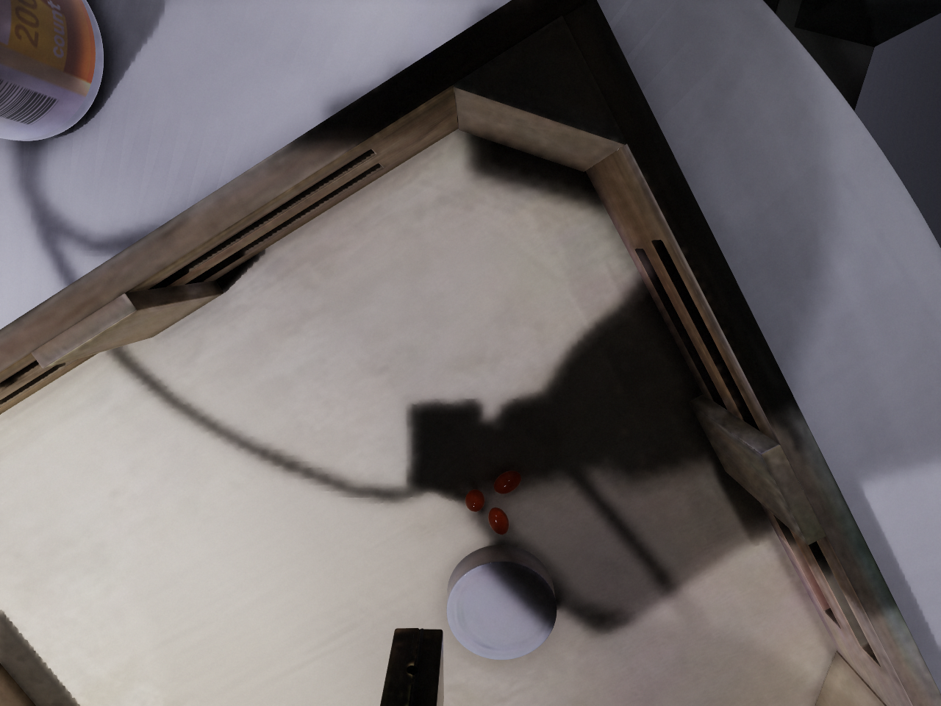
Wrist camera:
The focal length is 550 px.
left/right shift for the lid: right: 28 mm
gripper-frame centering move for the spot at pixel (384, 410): left: 17 mm / up: 41 mm
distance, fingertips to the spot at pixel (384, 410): 82 mm
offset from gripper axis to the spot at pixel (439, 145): right: 3 mm / up: 130 mm
